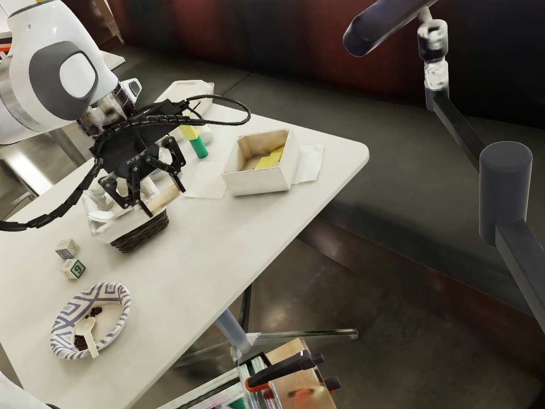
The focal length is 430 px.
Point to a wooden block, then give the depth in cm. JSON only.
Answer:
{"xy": [158, 206], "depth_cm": 75.6}

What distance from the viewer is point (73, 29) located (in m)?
0.563

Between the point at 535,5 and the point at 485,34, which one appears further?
the point at 485,34

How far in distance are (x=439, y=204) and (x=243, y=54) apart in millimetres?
1218

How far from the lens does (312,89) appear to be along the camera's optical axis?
169.3 centimetres

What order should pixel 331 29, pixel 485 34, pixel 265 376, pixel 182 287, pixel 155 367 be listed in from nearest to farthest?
pixel 265 376, pixel 155 367, pixel 182 287, pixel 485 34, pixel 331 29

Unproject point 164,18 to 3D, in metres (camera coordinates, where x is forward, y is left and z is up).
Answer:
(2.321, 0.580, 0.995)

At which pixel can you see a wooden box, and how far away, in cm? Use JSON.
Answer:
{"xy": [267, 179], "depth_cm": 87.1}

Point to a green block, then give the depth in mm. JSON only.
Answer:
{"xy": [197, 144], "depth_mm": 1048}

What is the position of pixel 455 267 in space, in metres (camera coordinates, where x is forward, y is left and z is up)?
(0.991, -0.418, -0.144)

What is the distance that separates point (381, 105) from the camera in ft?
4.822

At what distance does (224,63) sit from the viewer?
82.89 inches

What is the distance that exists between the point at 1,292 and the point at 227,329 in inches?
24.12

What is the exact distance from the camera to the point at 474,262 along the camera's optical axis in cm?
94.0

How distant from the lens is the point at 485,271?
92.5 centimetres

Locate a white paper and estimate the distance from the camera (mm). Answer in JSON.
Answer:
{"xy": [303, 169], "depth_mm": 917}

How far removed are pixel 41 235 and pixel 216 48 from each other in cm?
134.8

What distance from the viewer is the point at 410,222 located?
1066mm

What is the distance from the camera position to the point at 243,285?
2.446 feet

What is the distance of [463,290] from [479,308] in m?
0.064

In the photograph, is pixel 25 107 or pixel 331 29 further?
pixel 331 29
